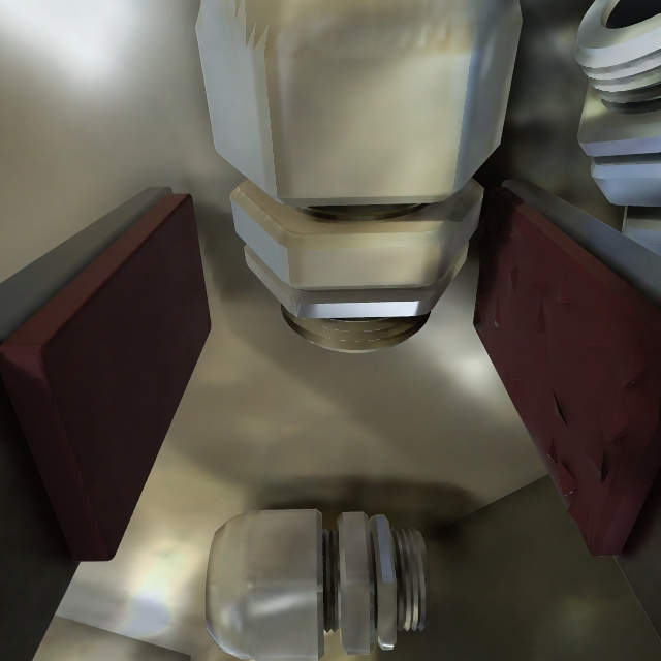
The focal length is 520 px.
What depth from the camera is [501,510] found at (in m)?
0.124

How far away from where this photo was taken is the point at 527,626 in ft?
0.344

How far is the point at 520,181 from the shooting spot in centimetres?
6.9

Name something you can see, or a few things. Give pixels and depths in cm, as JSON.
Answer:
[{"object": "gland", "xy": [339, 580], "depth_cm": 10.5}]

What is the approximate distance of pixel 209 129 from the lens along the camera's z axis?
72 mm

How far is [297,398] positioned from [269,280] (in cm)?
4.8

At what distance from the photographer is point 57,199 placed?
0.256ft

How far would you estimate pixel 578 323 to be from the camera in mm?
44

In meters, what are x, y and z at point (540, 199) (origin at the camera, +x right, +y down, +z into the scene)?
(0.025, -0.015, 0.061)

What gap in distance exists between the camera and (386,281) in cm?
5.4

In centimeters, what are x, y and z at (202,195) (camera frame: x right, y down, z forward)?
(-1.9, -2.0, 7.8)

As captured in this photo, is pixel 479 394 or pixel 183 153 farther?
pixel 479 394

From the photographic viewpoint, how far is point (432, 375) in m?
0.101

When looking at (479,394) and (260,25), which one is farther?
(479,394)

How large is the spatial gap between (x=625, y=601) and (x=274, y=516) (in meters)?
0.069

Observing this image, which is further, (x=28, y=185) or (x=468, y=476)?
(x=468, y=476)

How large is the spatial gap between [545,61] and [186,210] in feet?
0.167

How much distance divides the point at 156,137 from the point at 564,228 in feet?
0.180
